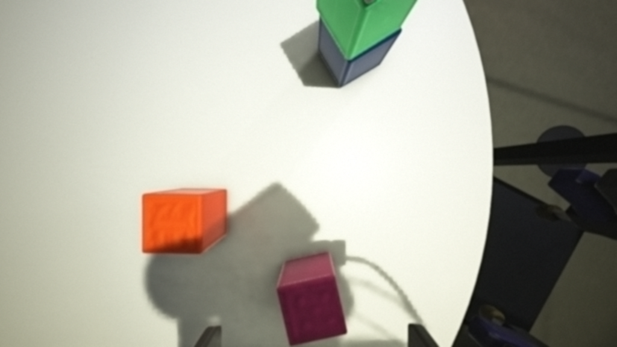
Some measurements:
up/down move to align with the orange block at <202, 211> (tool frame): up by 0.046 m
up/down move to align with the dark blue block at <345, 70> (tool frame): up by 0.174 m
up/down move to align with pixel <455, 184> (tool frame): up by 0.067 m
up/down move to align with pixel <453, 331> (tool frame): down by 0.100 m
forward gap from fingertips along the gripper's pointing direction to the dark blue block at <345, 70>: 0.073 m
